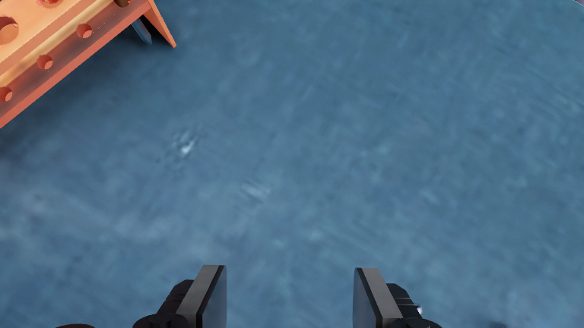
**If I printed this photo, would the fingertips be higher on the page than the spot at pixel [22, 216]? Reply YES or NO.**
NO

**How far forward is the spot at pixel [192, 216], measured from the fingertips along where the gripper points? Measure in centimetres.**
15.0

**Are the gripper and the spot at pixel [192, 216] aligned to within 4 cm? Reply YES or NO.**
NO

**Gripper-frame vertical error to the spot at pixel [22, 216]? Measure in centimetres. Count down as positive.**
1.2

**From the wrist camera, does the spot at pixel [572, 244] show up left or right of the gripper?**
right

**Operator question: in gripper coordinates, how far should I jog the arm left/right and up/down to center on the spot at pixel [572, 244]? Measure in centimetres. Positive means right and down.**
17.6, 3.1

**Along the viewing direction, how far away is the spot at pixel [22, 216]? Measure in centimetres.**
29.6

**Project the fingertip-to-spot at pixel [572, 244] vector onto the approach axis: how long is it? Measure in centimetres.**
15.5

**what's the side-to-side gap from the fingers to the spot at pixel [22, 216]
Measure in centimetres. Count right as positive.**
-16.4

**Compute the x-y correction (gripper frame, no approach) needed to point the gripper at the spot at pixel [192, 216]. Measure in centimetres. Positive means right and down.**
-6.2, 1.3

